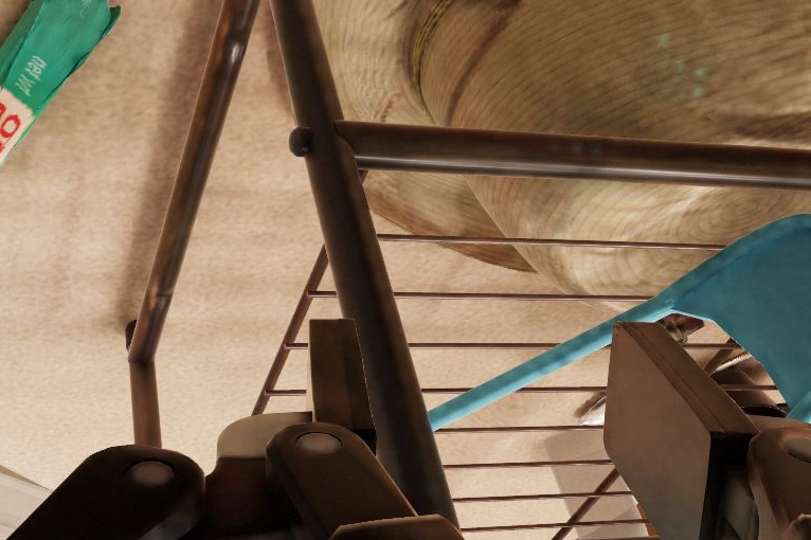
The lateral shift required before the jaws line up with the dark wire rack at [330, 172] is 0.5 inches to the left.
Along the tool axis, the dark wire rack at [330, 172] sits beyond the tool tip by 5.3 inches.
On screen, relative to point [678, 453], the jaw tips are higher.
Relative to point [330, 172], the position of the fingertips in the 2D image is lower.
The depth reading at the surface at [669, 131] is 14.9 inches.
